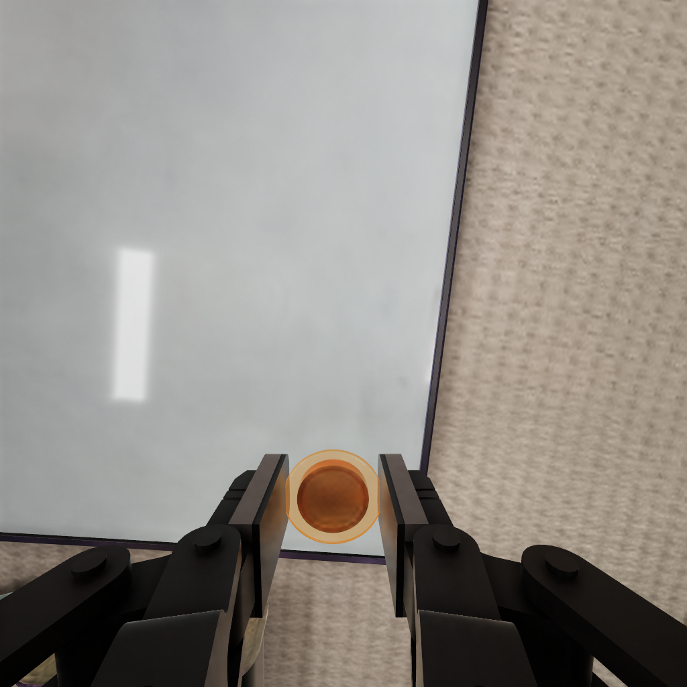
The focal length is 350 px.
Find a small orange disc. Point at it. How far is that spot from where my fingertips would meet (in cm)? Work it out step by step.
Where the fingertips would meet: pixel (333, 493), depth: about 10.5 cm
Small orange disc: pixel (320, 480), depth: about 10.4 cm
Forward = object depth - fingertip depth = 10.4 - 10.5 = -0.1 cm
Right of the fingertips: about -0.4 cm
Down from the fingertips: about -0.4 cm
Distance = sqrt(forward^2 + right^2 + down^2) = sqrt((-0.1)^2 + (-0.4)^2 + (-0.4)^2) = 0.6 cm
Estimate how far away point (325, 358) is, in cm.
15.9
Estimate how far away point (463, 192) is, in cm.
14.9
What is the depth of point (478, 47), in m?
0.140
